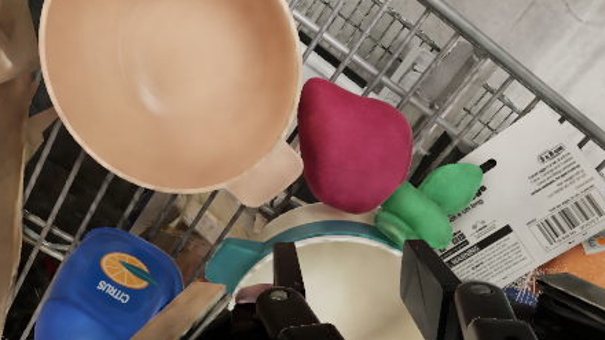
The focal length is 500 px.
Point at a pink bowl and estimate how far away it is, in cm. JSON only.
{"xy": [143, 57], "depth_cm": 27.5}
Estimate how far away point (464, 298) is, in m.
0.123
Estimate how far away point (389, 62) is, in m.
0.272
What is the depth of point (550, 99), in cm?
27.3
